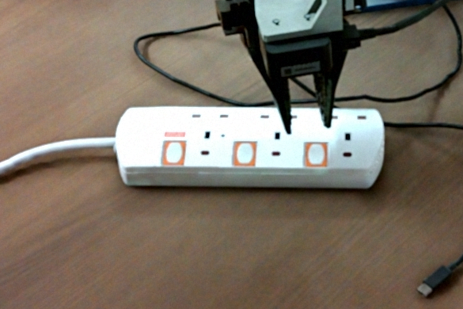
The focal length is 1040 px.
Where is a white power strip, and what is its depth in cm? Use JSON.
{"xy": [235, 156], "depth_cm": 79.4}
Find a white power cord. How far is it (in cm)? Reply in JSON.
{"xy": [95, 142], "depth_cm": 81.8}
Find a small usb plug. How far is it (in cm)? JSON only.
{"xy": [433, 280], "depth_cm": 72.2}
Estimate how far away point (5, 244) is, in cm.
76.2
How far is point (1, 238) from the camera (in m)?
0.767
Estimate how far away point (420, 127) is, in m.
0.852
